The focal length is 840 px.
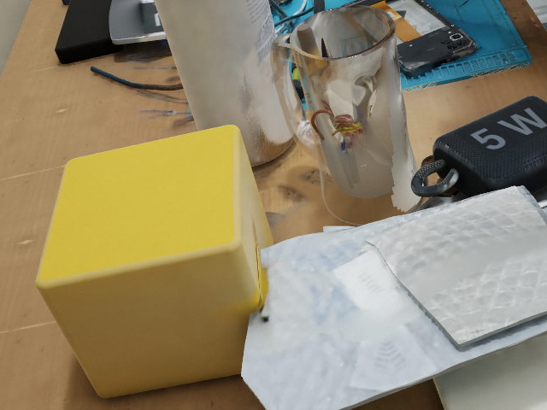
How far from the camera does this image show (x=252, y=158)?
2.254 ft

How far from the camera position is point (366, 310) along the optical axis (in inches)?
18.73

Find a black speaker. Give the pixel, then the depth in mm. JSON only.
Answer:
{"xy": [511, 154], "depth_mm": 570}

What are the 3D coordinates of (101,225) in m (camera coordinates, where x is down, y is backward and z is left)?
(0.012, -0.505, 0.103)

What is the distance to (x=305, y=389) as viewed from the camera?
17.46 inches

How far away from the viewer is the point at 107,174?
54.6cm

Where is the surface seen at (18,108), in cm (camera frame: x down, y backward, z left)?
(-10.0, -87.1, 26.2)

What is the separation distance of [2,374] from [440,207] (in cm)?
31.7

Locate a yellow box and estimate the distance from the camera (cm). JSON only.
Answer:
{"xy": [149, 235], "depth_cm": 48.7}

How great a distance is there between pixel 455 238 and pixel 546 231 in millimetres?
51

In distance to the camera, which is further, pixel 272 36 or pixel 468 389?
pixel 272 36

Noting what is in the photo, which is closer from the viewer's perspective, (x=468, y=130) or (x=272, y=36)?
(x=468, y=130)

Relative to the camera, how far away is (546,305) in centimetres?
43.9

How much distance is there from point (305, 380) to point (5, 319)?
10.91 inches

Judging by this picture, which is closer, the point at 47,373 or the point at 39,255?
the point at 47,373

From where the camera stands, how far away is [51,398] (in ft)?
1.815

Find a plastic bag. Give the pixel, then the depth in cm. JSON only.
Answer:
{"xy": [326, 289], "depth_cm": 49.5}

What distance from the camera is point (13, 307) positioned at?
2.071ft

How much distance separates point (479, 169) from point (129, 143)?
13.34 inches

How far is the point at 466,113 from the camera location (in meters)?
0.691

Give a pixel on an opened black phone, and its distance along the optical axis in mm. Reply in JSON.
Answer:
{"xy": [456, 38], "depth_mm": 762}
